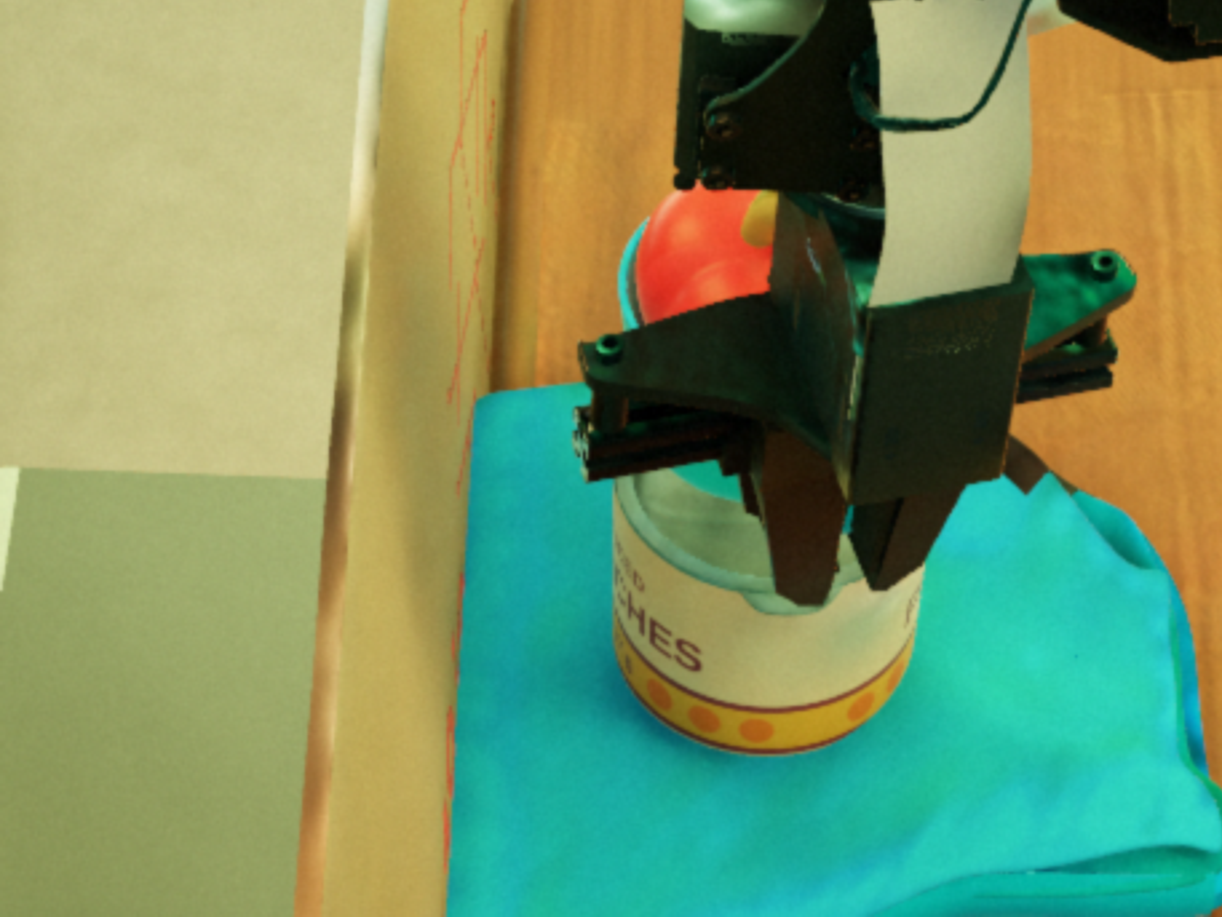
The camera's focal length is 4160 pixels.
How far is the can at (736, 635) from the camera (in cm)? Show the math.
True span ≈ 6.0 cm
Edges: (612, 603), (900, 678)
Apparent span = √((900 - 612)² + (678 - 603)²) = 298 px
Depth = focal length × true span / apparent span = 4160 × 6.0 / 298 = 83.8 cm
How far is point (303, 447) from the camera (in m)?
1.81
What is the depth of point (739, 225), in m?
0.76
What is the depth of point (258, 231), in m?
1.90
